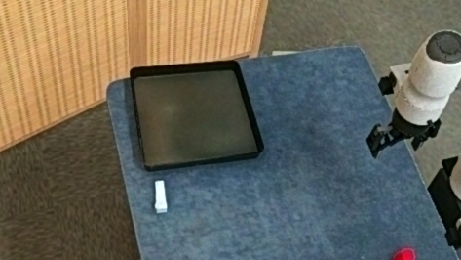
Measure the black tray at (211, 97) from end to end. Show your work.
Physical span ≈ 28.7 cm
Edges: (135, 120), (252, 106)
Span in the image = √((252 - 135)² + (120 - 106)²) = 118 px
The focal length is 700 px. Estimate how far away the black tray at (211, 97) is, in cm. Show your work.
Distance from the camera = focal length × physical span / span in the image = 700 × 28.7 / 118 = 170.3 cm
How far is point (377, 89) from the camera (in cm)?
190.4
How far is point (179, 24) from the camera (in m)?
2.462
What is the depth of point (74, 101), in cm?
243.7
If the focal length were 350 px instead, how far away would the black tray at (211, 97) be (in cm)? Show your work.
Distance from the camera = focal length × physical span / span in the image = 350 × 28.7 / 118 = 85.1 cm
